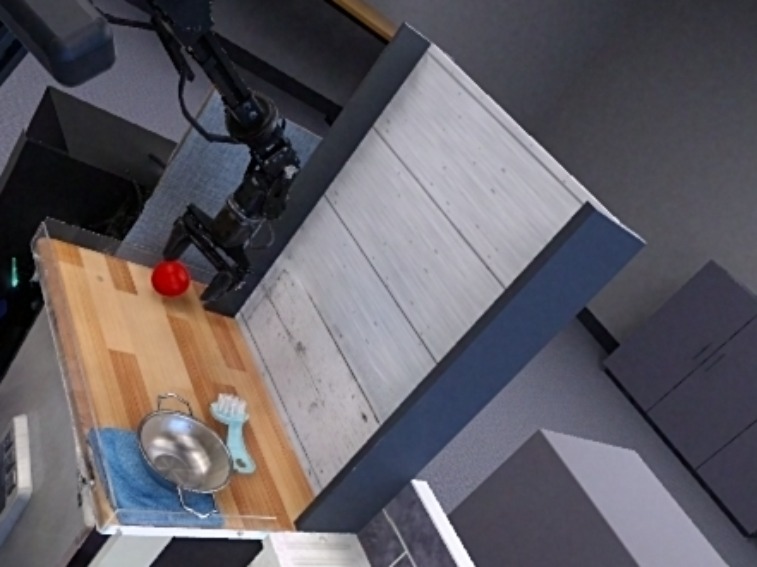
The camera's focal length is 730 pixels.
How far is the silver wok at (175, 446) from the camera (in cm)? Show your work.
Physical span ≈ 9.4 cm
Opposite edges: (147, 415), (216, 491)
Span in pixels = √((216 − 147)² + (491 − 415)²) = 103 px
Distance = focal length × physical span / span in pixels = 730 × 9.4 / 103 = 66.6 cm
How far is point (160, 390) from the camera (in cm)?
76.0
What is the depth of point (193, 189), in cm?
89.4
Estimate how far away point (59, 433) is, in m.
0.702
